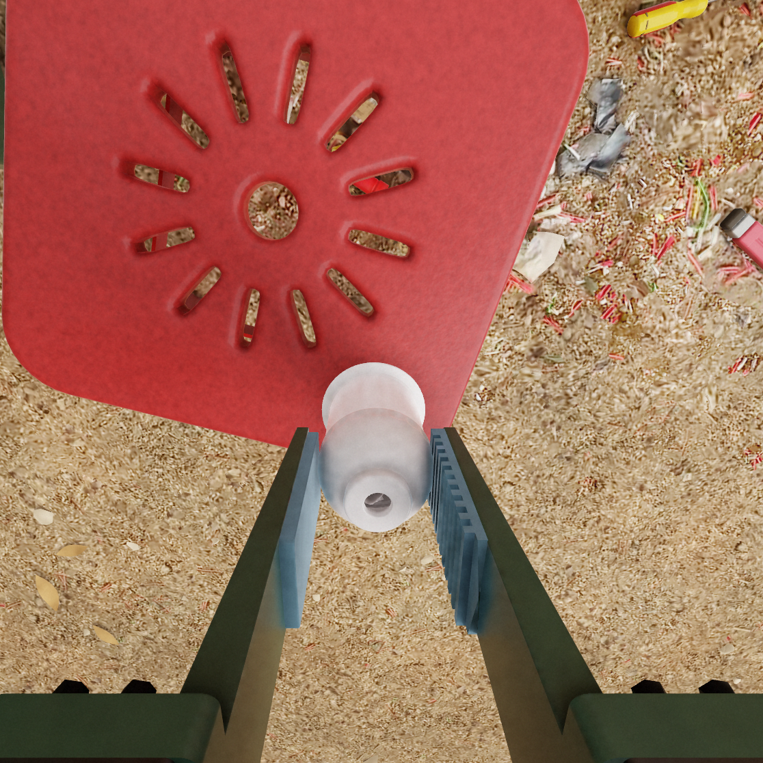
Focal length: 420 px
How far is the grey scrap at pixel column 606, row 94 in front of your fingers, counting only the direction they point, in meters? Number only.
0.319

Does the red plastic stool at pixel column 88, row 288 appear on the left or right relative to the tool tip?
left

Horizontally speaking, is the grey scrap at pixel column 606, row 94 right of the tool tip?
yep

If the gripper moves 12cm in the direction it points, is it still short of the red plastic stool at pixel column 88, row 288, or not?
nope

